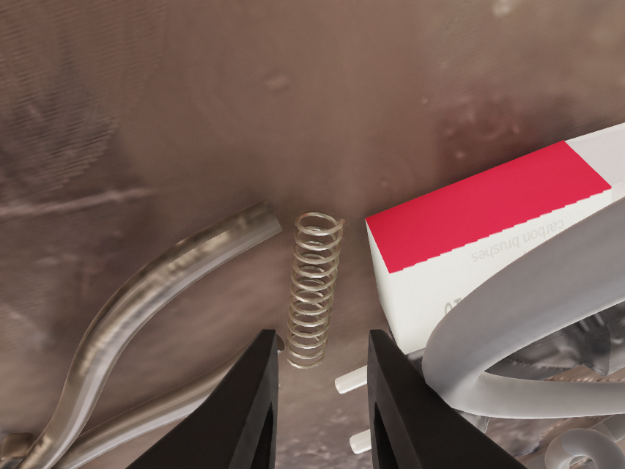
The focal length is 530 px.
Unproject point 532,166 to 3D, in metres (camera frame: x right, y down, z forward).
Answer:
(0.049, -0.015, 0.119)

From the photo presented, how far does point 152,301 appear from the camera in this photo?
113mm

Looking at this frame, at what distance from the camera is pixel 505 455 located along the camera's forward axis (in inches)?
2.55

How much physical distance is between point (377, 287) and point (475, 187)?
0.036 m

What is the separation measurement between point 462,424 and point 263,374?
33mm

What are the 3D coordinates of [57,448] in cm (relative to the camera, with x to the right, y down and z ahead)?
(-6.6, 5.6, 13.9)

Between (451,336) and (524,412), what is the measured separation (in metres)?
0.062

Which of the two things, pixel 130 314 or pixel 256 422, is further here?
pixel 130 314

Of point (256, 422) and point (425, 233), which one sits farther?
point (425, 233)

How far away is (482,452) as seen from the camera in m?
0.065

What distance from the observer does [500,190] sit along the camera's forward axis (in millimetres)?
117

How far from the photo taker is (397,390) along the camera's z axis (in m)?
0.082

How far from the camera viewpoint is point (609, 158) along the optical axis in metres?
0.114

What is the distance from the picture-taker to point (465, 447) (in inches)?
2.62

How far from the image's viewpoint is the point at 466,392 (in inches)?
3.22

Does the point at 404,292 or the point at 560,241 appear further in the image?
the point at 404,292

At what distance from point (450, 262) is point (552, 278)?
0.202ft
